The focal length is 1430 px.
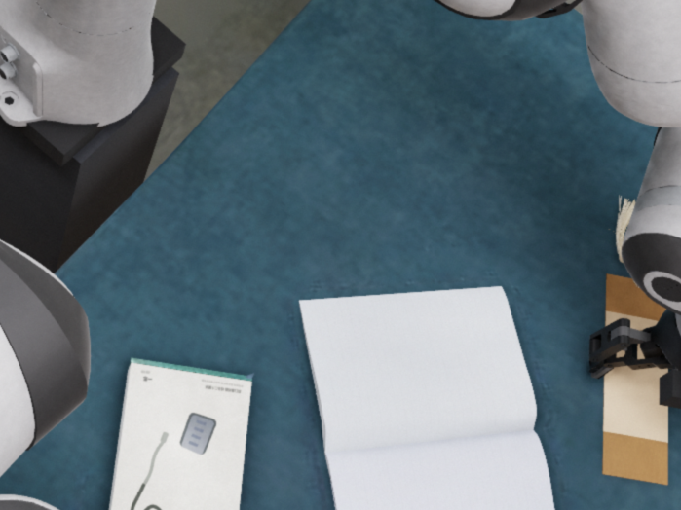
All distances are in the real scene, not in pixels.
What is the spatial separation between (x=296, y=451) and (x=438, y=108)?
396 millimetres

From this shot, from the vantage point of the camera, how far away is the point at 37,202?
1.469 m

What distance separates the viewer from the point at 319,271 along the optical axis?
1.352 meters

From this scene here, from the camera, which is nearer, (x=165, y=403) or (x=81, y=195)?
(x=165, y=403)

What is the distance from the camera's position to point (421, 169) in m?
1.424

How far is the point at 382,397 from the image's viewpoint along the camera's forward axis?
130.5cm

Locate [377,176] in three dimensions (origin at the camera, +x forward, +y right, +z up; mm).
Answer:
(1407, 37, 77)

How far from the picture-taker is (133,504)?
1200 mm

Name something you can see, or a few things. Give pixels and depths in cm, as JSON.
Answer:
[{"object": "open white notebook", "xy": [407, 508], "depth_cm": 127.9}, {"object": "white box", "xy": [181, 452], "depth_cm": 122.8}]

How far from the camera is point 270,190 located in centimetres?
137.1

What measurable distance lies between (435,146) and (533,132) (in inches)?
4.43

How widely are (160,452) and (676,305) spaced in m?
0.451

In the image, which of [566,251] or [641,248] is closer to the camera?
[641,248]

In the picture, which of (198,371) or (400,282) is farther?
(400,282)

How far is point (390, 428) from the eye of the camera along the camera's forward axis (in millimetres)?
1299

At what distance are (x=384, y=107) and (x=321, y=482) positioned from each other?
39.4 cm

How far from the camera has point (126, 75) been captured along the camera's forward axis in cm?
128.8

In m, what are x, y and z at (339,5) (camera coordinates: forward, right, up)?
(1.472, -0.001, 0.257)
